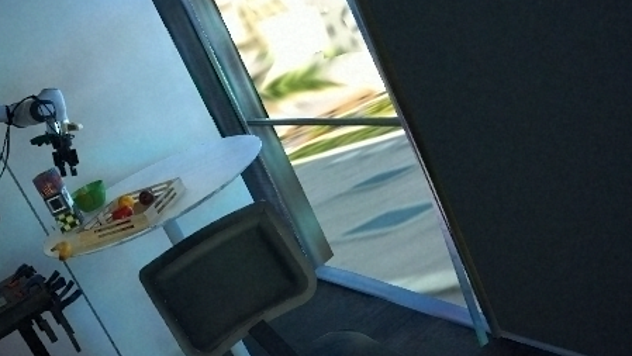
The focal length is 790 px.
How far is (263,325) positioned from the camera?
237.5 cm

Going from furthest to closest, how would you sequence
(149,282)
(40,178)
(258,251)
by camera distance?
(40,178) → (258,251) → (149,282)

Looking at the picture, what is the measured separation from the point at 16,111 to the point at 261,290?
129.2cm

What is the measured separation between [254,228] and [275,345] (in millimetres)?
354

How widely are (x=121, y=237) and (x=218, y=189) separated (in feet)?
1.187

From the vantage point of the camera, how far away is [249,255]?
2412mm

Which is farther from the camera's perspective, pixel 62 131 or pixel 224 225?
pixel 62 131

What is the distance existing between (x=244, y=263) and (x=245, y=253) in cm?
3.0

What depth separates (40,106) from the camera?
9.461 ft

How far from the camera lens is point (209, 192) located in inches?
106.41

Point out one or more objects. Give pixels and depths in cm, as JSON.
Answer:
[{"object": "checkered cube", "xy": [68, 223], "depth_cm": 299.5}, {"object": "wooden tray", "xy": [95, 234], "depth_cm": 269.4}, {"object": "colourful cube", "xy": [52, 178], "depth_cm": 294.1}, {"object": "fabric cube", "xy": [62, 197], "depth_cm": 296.7}, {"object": "green bowl", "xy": [90, 190], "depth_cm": 310.2}, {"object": "chair", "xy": [200, 307], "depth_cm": 234.1}]

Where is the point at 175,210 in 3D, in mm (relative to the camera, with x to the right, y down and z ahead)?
(-476, 109, 2672)

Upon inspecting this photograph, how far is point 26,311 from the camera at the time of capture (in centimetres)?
257.1

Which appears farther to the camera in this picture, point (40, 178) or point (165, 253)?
point (40, 178)

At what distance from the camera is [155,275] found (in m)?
2.283

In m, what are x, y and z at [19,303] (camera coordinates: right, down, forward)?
(-1.003, 0.423, 2.658)

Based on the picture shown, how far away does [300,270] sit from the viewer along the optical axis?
2432mm

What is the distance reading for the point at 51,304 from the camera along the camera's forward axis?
2.568 meters
